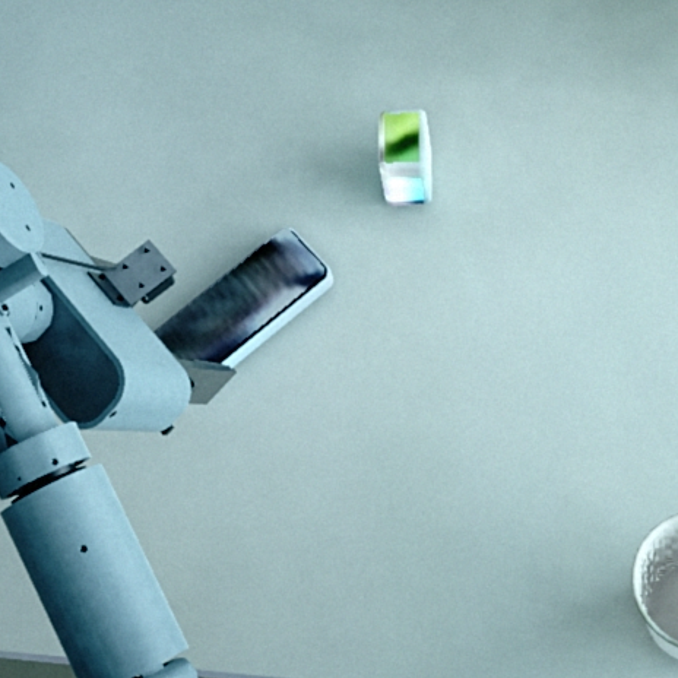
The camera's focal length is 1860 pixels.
Q1. What is the Euclidean distance between the small white box located at (395, 152) and the spot at pixel (645, 450) in m? Answer in a sentence.
A1. Between the small white box located at (395, 152) and the spot at pixel (645, 450), the distance is 0.25 m.

Q2. Q: distance between the spot at pixel (569, 541) and the spot at pixel (653, 507) in m? Answer in a sentence.
A2. The estimated distance from the spot at pixel (653, 507) to the spot at pixel (569, 541) is 0.06 m.

Q3. What is the distance between the camera and the small white box located at (395, 152) in m? Answer in a sentence.
A3. The distance from the camera to the small white box located at (395, 152) is 1.20 m.

Q4. What's the distance from my viewpoint to the spot at pixel (653, 507) in m? Answer in a sentence.
A4. The spot at pixel (653, 507) lies at roughly 1.16 m from the camera.

